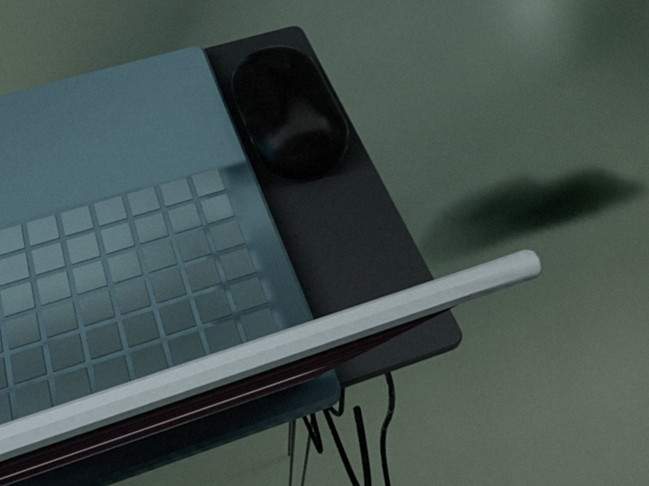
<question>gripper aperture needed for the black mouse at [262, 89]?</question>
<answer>Just about 2.1 in.</answer>
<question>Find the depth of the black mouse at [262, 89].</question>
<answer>Roughly 17.3 in from the viewpoint.</answer>
